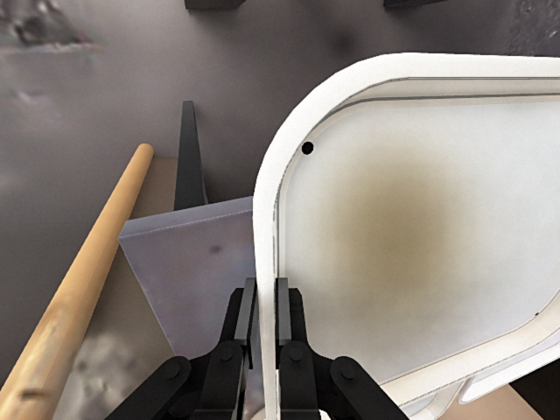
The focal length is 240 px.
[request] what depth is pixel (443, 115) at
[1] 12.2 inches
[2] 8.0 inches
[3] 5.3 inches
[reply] [3] 5.3 inches
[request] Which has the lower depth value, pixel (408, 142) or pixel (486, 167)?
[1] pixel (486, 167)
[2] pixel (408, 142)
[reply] [2] pixel (408, 142)
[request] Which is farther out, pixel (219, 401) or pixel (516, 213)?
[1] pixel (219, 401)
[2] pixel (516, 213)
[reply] [2] pixel (516, 213)
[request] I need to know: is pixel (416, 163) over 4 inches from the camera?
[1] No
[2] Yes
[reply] [2] Yes
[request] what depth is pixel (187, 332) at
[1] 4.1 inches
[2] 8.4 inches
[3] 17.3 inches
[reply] [2] 8.4 inches
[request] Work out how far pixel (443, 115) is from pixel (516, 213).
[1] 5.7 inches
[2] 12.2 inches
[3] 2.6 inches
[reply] [1] 5.7 inches
